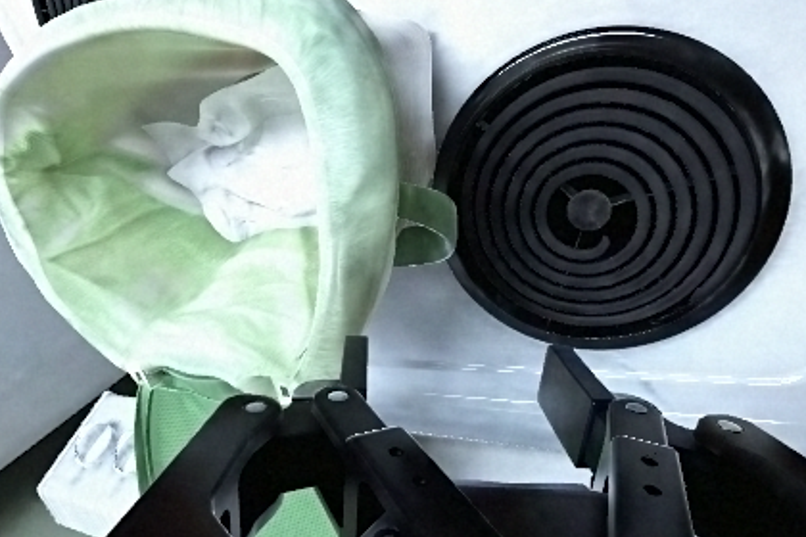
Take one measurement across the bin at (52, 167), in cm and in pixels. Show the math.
True size ≈ 30.1 cm
Opposite edges: (38, 286), (431, 85)
Size in pixels = √((431 - 38)² + (286 - 85)²) = 441 px
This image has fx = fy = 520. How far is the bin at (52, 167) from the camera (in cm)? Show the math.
Depth = focal length × true size / size in pixels = 520 × 30.1 / 441 = 35.5 cm
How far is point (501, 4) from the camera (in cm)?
34.8
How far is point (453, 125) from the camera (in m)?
0.40
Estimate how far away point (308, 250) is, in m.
0.41
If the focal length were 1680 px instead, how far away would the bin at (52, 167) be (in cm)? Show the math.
Depth = focal length × true size / size in pixels = 1680 × 30.1 / 441 = 114.7 cm
